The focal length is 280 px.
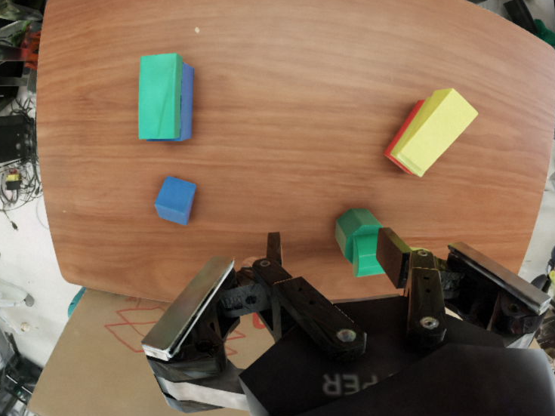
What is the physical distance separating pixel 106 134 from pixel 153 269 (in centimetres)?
14.2

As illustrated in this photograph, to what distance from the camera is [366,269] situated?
198 mm

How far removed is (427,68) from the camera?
20.3cm

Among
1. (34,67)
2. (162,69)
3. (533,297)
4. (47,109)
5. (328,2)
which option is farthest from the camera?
(34,67)

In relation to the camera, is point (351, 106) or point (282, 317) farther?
point (351, 106)

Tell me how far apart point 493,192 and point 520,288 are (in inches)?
8.66

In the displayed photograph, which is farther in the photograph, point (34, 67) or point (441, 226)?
point (34, 67)

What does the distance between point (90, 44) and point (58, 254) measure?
23.5 centimetres

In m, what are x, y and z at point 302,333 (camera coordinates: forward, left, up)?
(0.081, -0.008, -0.039)

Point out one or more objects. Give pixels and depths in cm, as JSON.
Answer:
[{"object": "blue block", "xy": [172, 201], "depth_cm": 22.4}, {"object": "yellow block", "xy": [445, 109], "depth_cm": 16.6}, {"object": "green block", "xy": [155, 105], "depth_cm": 17.2}]

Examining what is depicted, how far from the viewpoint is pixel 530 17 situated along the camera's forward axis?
65.3cm

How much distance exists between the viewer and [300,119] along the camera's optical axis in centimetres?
22.0

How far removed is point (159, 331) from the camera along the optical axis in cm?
7.1

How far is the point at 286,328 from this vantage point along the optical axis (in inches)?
3.89

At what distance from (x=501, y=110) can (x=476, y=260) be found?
217 mm

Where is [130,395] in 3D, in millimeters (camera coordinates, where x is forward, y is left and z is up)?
(192, 135, -171)

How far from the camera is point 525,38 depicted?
18.2cm

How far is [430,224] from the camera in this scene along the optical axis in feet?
0.82
